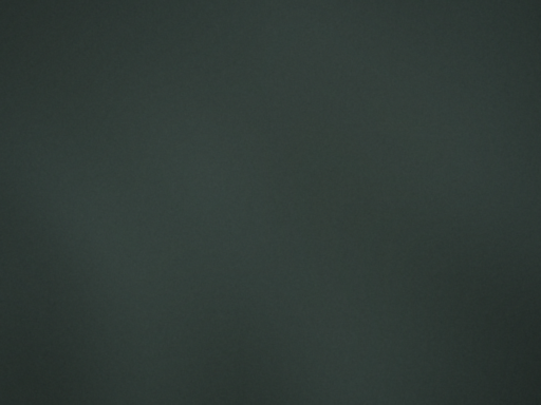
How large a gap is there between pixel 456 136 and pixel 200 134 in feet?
0.491

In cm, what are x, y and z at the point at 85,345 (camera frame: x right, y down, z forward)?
(-12.3, 9.5, 75.8)

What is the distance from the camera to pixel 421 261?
25.40 inches

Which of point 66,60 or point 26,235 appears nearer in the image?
point 66,60

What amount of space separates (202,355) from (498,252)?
20.8cm

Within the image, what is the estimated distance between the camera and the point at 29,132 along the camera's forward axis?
0.704 meters

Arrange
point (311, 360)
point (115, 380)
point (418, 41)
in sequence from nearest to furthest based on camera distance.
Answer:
point (418, 41) < point (311, 360) < point (115, 380)

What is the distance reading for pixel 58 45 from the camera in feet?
2.204

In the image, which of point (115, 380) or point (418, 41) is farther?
point (115, 380)

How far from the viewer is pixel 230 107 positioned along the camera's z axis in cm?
64.8

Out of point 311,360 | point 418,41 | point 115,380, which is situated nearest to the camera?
point 418,41

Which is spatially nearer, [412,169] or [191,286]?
[412,169]

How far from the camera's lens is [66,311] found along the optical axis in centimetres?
75.2

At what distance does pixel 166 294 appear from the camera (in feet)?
2.354

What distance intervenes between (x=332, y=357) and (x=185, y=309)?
0.320ft

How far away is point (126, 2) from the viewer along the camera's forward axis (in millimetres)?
645

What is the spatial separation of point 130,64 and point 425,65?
0.173 m

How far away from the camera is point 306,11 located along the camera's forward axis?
60.9 centimetres

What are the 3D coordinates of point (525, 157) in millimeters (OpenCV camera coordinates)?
(134, -23, 600)

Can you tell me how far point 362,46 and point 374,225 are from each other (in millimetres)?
104

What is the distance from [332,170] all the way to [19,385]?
297 mm

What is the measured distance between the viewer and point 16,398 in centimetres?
80.1

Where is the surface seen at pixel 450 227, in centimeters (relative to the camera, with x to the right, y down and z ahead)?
(9.9, 1.4, 63.1)
